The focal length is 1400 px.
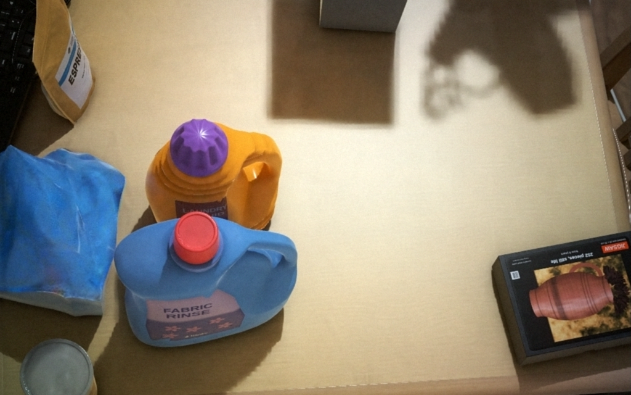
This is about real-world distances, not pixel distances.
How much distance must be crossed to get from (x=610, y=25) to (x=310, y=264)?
133.3 cm

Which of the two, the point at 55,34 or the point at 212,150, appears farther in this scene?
the point at 55,34

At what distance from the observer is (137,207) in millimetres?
1940

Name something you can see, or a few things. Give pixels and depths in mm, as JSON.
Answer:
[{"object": "brown paper pouch", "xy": [77, 79], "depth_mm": 1928}, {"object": "blue detergent bottle", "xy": [195, 276], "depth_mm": 1657}, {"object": "black box", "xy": [578, 299], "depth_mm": 1890}]

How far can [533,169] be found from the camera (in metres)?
2.01

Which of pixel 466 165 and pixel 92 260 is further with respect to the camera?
pixel 466 165

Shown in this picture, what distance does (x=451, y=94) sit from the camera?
2.04 m

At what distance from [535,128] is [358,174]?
0.27 m

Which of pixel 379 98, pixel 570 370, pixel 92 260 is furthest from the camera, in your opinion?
pixel 379 98

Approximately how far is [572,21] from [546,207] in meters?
0.31

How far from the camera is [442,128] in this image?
2.02m

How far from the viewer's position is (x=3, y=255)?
181.3 cm

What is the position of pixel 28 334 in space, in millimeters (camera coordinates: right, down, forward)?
(-383, 182, 1863)

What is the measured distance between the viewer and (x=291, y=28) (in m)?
2.06

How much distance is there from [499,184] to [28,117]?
26.60 inches

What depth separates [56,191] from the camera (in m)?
1.81

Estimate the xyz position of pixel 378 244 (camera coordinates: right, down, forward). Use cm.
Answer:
(8.8, 6.5, 195.0)

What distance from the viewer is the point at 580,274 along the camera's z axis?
190.3 centimetres
